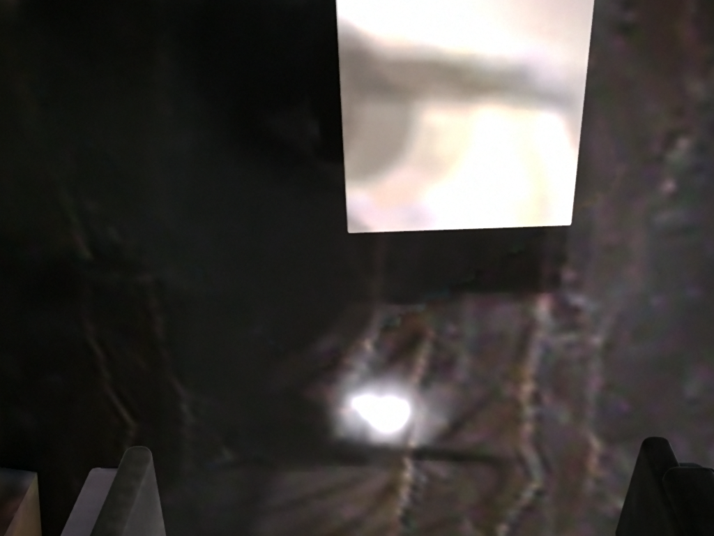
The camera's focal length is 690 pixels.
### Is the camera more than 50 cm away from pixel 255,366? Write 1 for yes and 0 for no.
0

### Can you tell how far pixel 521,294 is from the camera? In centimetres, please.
It's about 21.9 cm away.

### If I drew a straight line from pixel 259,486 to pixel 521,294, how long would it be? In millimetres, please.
Roughly 119 mm.

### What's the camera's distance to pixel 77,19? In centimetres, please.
Depth: 18.3 cm.

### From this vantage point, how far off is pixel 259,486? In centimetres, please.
Approximately 25.4 cm.

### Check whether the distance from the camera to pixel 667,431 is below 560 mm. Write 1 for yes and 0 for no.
1

